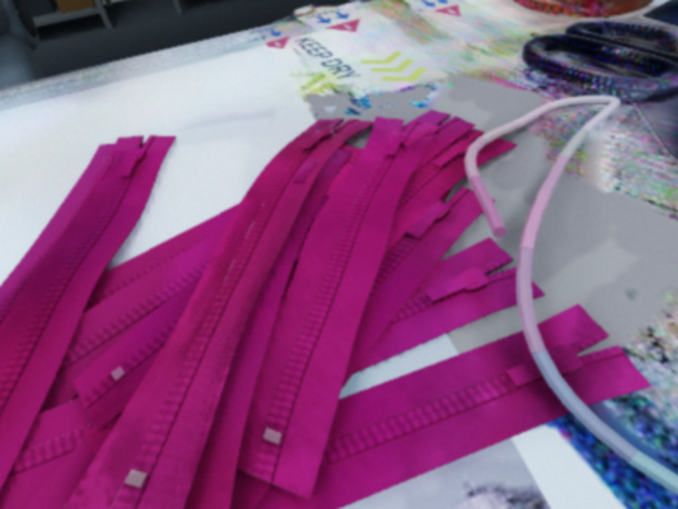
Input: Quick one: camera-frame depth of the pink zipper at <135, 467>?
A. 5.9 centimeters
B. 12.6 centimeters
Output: B. 12.6 centimeters
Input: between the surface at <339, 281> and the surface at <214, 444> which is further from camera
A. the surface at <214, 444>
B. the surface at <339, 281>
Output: B. the surface at <339, 281>
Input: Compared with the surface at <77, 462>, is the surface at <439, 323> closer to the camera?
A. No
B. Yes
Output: A. No
